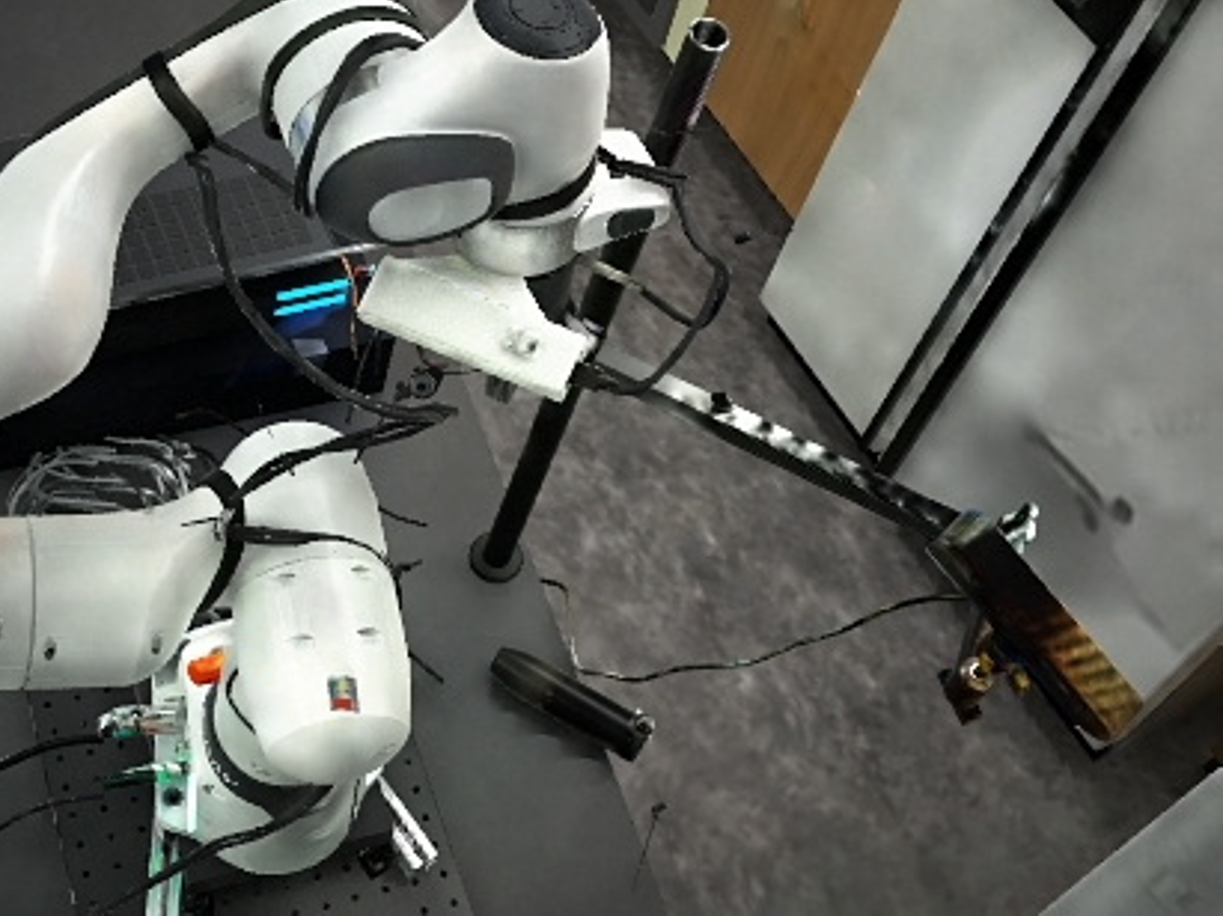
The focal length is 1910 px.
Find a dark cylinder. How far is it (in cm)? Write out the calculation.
Position in the image: (626, 724)
Endpoints: (497, 654), (645, 742)
Apparent span = sqrt((645 - 497)^2 + (742 - 654)^2) = 172 px
True span: about 14.9 cm
Distance from the camera = focal length * true span / apparent span = 1910 * 14.9 / 172 = 165.5 cm
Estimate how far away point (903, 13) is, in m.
2.503
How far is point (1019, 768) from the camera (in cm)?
270.4
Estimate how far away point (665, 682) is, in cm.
270.1
